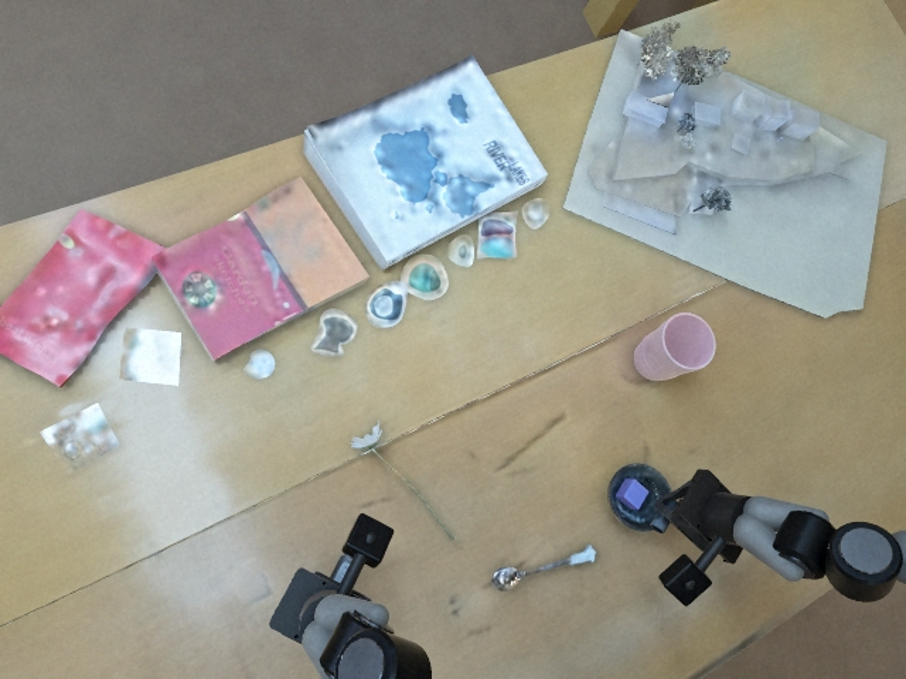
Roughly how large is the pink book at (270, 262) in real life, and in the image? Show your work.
Physical size ≈ 22.5 cm
Endpoints: (181, 312), (335, 227)
Size in the image = √((335 - 181)² + (312 - 227)²) = 176 px
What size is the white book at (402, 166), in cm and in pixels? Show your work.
Physical size ≈ 28.6 cm
Endpoints: (336, 202), (508, 110)
Size in the image = √((508 - 336)² + (202 - 110)²) = 195 px
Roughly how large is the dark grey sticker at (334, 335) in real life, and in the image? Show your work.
Physical size ≈ 6.4 cm
Endpoints: (327, 356), (343, 311)
Size in the image = √((343 - 327)² + (356 - 311)²) = 48 px
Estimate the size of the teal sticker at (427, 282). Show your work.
Physical size ≈ 6.7 cm
Endpoints: (412, 257), (437, 298)
Size in the image = √((437 - 412)² + (298 - 257)²) = 48 px
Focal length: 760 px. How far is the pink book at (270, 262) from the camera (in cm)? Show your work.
Distance from the camera = focal length × physical size / size in the image = 760 × 22.5 / 176 = 97.2 cm
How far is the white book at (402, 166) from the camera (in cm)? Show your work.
Distance from the camera = focal length × physical size / size in the image = 760 × 28.6 / 195 = 111.5 cm
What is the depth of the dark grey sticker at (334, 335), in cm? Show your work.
Distance from the camera = focal length × physical size / size in the image = 760 × 6.4 / 48 = 101.3 cm
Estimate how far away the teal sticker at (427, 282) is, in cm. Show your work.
Distance from the camera = focal length × physical size / size in the image = 760 × 6.7 / 48 = 106.1 cm
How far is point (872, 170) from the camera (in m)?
1.28
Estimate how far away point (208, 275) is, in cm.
95.1
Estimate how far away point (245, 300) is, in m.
0.95
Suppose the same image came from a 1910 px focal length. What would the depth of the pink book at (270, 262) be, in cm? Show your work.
Distance from the camera = focal length × physical size / size in the image = 1910 × 22.5 / 176 = 244.2 cm
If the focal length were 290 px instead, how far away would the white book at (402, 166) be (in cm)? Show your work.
Distance from the camera = focal length × physical size / size in the image = 290 × 28.6 / 195 = 42.5 cm
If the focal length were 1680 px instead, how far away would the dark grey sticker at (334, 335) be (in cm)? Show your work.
Distance from the camera = focal length × physical size / size in the image = 1680 × 6.4 / 48 = 224.0 cm
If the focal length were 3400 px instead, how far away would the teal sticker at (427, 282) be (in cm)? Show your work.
Distance from the camera = focal length × physical size / size in the image = 3400 × 6.7 / 48 = 474.6 cm
